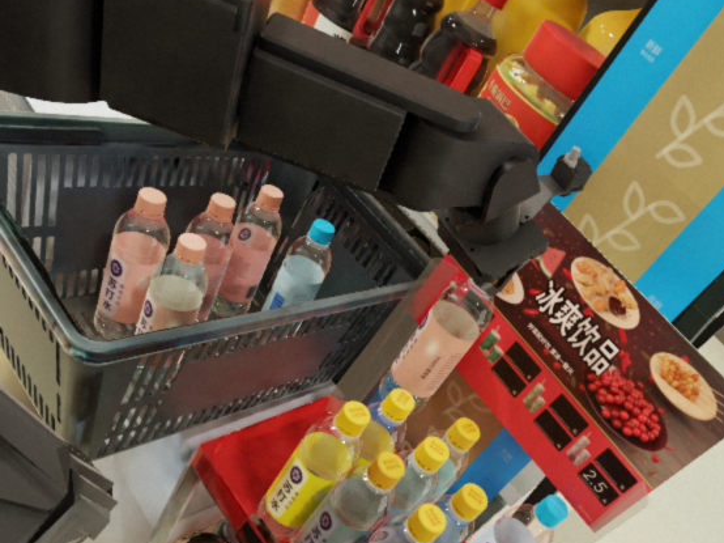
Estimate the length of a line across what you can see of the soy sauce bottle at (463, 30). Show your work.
Physical size ~ 8.2 cm
Edge pixels: (442, 17), (497, 51)
Size in the image = sqrt((497 - 442)**2 + (51 - 17)**2) = 65 px
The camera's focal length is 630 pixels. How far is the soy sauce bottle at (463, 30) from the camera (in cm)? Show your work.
Distance from the camera = focal length * physical size / size in the image = 630 * 8.2 / 65 = 79.5 cm
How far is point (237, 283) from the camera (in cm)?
87.8
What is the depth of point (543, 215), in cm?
64.7
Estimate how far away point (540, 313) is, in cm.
66.5
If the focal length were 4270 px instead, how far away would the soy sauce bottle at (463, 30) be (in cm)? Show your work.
Distance from the camera = focal length * physical size / size in the image = 4270 * 8.2 / 65 = 538.7 cm
